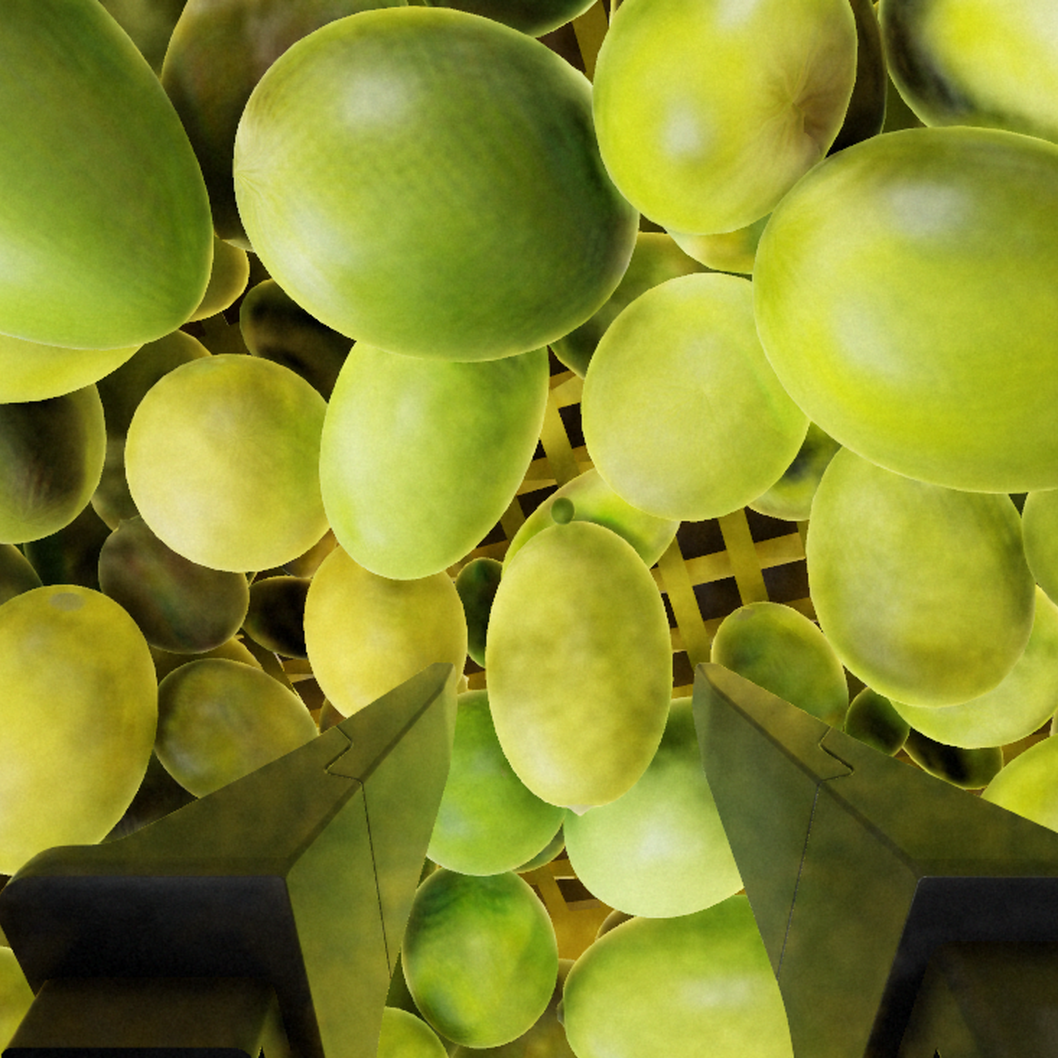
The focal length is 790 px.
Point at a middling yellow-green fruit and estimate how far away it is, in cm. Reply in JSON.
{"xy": [605, 713], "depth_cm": 14.0}
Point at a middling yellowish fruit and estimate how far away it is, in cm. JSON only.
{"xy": [211, 440], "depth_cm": 14.1}
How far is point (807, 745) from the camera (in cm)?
10.5
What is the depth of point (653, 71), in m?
0.077
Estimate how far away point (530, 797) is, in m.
0.168
